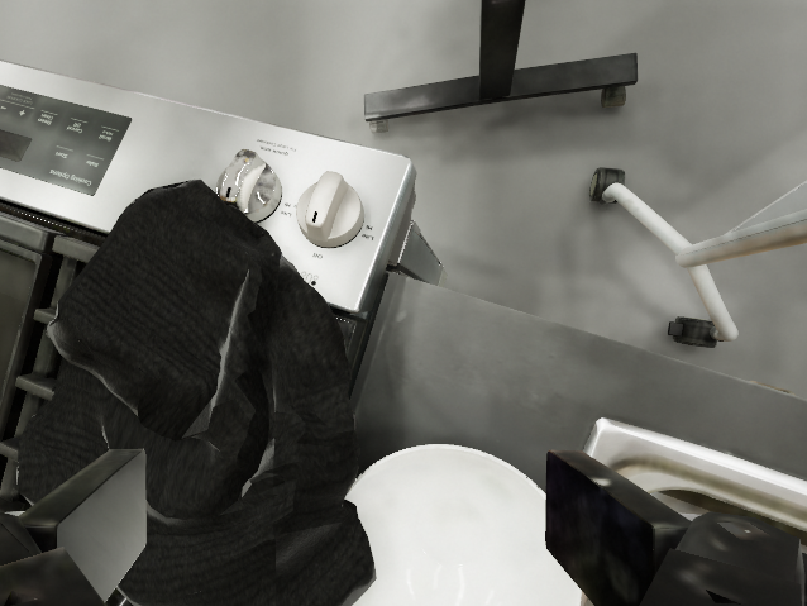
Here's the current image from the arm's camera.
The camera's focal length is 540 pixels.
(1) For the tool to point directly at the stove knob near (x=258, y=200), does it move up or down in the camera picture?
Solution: Up
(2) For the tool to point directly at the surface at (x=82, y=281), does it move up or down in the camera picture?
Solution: Up
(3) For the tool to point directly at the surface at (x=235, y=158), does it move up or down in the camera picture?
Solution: Up
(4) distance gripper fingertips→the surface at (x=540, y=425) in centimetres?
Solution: 35.5 centimetres
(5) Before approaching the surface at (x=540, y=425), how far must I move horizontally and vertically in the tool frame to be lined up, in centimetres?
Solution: 16.8 centimetres to the right / 6.9 centimetres down
